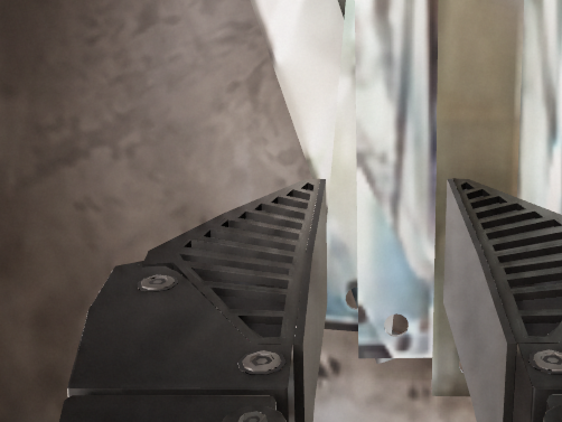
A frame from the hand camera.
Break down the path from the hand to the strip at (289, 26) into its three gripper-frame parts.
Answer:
To get to the strip at (289, 26): 2.1cm to the left, 4.1cm up and 3.1cm forward.
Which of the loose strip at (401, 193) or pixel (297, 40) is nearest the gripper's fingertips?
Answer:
The loose strip at (401, 193) sits closer.
